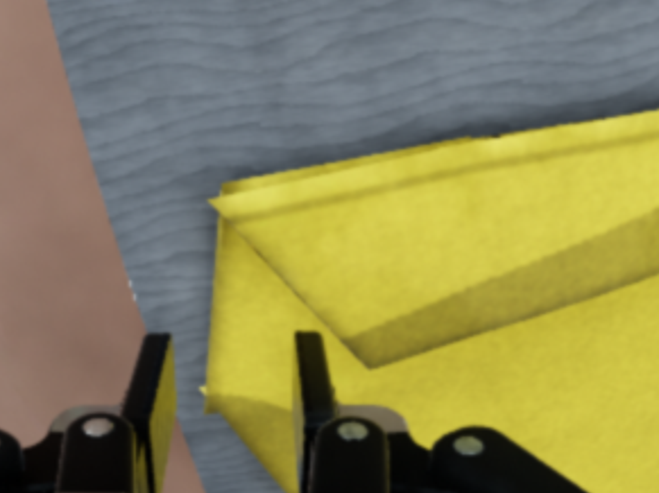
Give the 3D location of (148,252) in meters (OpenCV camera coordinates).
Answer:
(-0.047, 0.002, 0.179)

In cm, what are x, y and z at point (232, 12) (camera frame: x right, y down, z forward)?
(-2.2, -5.2, 15.1)

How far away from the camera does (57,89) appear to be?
0.246 meters

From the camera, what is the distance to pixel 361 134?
16.8 centimetres

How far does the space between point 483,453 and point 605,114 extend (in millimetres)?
101

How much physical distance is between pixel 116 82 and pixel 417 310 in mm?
94

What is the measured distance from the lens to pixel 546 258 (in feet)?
0.585

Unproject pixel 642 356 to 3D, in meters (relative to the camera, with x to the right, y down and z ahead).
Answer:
(0.096, 0.036, 0.204)

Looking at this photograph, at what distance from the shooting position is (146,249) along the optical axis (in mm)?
178

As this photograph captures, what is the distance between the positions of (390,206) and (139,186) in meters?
0.062

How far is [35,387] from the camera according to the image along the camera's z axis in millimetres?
313

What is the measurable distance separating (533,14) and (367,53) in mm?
41

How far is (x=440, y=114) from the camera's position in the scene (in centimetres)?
16.7

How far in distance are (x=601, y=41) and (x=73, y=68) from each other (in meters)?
0.129

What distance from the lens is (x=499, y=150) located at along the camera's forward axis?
165 millimetres

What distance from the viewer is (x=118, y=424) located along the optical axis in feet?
0.369

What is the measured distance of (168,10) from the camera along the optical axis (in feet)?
0.492
